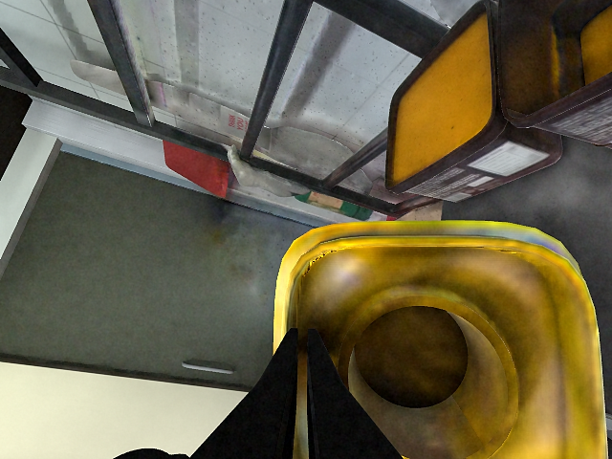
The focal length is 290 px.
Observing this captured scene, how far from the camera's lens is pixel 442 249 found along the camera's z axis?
10.5 centimetres

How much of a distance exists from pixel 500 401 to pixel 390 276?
50 millimetres

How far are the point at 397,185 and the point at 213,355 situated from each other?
1.410 m

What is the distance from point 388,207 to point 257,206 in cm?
81.5

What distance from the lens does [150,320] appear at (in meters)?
1.420

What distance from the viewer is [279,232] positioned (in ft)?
5.583

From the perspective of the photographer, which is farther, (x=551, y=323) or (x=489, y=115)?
(x=489, y=115)

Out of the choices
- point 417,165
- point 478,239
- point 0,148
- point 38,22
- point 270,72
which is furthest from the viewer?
point 0,148

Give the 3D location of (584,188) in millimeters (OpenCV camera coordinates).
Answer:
(287, -42, 302)

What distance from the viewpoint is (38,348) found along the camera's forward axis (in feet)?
4.159

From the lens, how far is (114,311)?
4.523ft

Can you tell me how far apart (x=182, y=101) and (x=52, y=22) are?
1.239ft

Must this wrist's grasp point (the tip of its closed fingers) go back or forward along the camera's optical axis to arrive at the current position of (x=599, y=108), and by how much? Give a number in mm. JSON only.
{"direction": "forward", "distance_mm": 122}

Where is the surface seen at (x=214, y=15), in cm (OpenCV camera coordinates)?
(-21.9, -51.3, 70.4)

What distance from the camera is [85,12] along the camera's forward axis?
0.779 metres

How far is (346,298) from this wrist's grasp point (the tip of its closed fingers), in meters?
0.022

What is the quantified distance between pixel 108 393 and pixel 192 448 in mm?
452

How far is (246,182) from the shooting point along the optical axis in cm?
98.5

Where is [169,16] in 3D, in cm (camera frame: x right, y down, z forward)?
(-34.1, -53.3, 73.4)

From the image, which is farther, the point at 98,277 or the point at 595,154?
the point at 98,277

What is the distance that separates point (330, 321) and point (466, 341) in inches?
2.33

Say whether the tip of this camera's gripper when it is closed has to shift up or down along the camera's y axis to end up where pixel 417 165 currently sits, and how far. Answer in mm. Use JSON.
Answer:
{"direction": "up", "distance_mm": 128}

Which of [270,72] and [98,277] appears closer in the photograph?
[270,72]

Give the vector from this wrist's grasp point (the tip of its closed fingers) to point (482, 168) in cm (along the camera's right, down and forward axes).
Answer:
(21.5, -11.4, 24.9)

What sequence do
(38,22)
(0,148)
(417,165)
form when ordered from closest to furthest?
(417,165)
(38,22)
(0,148)

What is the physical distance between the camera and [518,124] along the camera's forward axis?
26.1 cm

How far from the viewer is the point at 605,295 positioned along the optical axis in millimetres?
263
